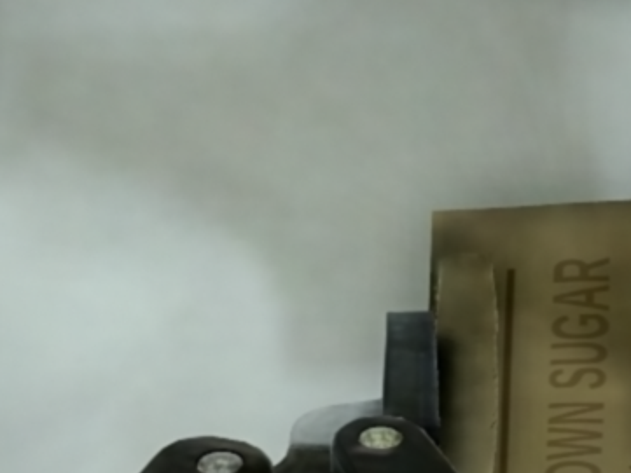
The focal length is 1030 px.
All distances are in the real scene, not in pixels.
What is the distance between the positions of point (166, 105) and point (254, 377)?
0.188 ft

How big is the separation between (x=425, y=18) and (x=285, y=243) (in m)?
0.051

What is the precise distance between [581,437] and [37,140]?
4.52 inches

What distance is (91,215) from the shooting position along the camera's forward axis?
0.666ft

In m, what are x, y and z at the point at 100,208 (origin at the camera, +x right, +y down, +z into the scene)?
(-0.042, -0.006, 0.203)

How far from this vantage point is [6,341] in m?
0.210

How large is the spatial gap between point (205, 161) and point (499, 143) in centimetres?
5.6

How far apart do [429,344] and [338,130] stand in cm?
6.0

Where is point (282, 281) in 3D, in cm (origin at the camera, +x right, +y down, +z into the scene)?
(-0.7, 0.9, 20.3)

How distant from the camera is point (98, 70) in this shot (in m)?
0.196

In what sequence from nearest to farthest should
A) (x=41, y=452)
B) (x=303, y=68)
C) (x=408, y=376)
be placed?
(x=408, y=376)
(x=303, y=68)
(x=41, y=452)

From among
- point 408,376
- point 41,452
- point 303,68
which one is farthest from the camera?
point 41,452

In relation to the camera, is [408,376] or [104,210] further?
[104,210]

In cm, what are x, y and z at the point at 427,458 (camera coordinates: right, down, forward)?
(1.3, 2.5, 11.6)

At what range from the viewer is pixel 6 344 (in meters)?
0.210

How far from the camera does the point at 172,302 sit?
20.6 cm

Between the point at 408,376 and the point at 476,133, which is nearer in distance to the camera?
the point at 408,376

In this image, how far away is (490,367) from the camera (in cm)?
15.1

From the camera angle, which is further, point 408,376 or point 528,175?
point 528,175

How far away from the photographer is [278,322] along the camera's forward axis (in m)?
0.205

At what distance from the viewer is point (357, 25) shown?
7.53 inches

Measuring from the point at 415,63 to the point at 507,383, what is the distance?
6.4 cm

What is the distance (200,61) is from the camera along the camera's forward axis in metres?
0.195
